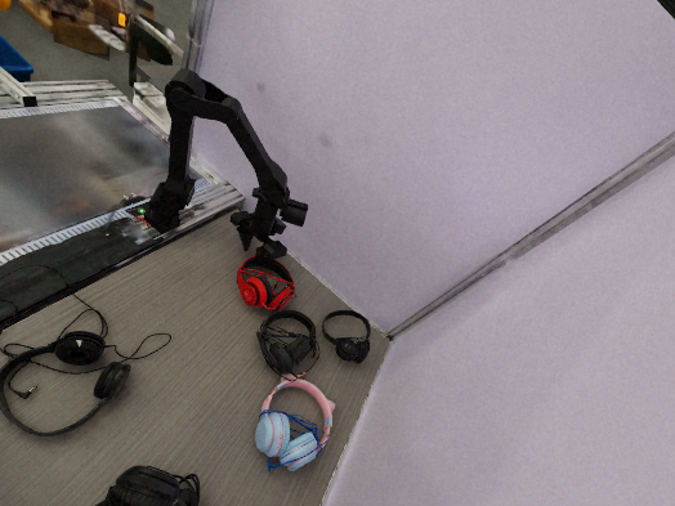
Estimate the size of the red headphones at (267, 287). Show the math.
Physical span ≈ 17.6 cm
Endpoints: (243, 263), (285, 305)
Span in pixels = √((285 − 243)² + (305 − 263)²) = 59 px
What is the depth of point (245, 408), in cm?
71.8
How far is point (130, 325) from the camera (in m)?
0.682
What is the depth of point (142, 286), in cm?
74.0
